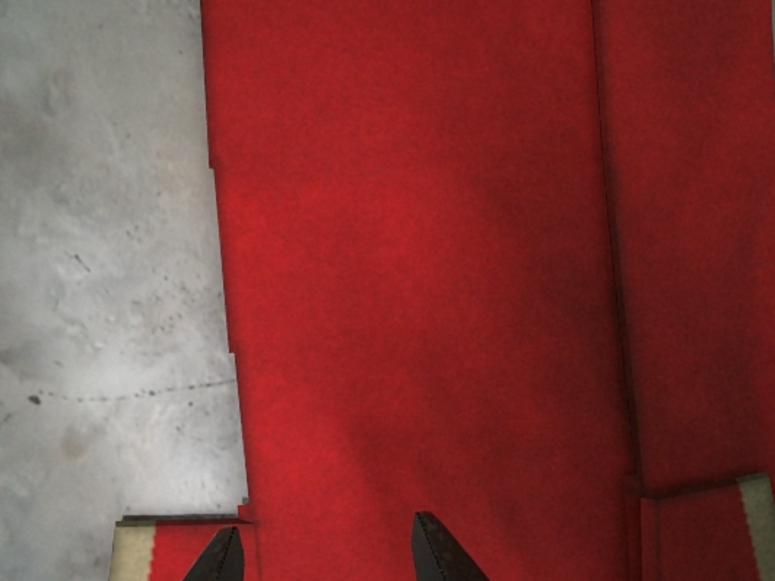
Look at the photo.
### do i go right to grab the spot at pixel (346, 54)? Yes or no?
yes

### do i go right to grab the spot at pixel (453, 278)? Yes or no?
yes

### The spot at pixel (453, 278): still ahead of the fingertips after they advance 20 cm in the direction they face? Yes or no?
no

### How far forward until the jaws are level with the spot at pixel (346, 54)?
~12.5 cm

